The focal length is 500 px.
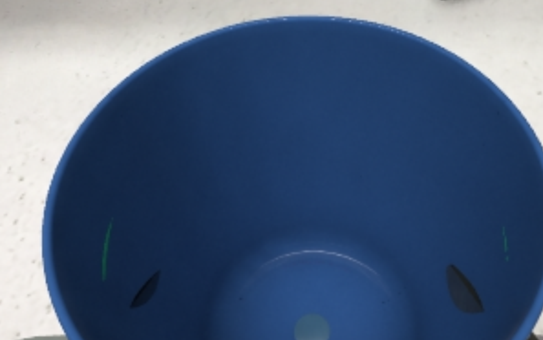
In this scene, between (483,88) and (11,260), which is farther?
(11,260)

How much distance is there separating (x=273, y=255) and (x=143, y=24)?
0.22 metres

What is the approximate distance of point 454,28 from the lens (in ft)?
0.97

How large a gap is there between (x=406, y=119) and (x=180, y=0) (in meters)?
0.26

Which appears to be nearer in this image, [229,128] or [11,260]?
[229,128]

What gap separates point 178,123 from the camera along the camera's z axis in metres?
0.11

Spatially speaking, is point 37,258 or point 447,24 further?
point 447,24

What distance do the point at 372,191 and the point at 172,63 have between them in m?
0.06

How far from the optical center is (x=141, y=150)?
0.10 metres

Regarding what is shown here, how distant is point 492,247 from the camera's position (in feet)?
0.30

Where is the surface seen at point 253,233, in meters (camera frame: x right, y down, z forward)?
(-0.004, 0.017, 0.141)

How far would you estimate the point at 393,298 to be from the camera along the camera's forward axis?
0.14 meters

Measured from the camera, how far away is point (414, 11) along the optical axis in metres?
0.31

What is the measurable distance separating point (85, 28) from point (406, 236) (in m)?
0.27

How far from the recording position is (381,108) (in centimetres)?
11.1

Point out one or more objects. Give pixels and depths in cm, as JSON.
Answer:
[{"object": "blue cup", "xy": [258, 339], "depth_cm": 13.4}]

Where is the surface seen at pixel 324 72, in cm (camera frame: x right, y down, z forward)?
(1.2, -2.2, 11.0)

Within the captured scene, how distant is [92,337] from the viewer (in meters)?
0.07
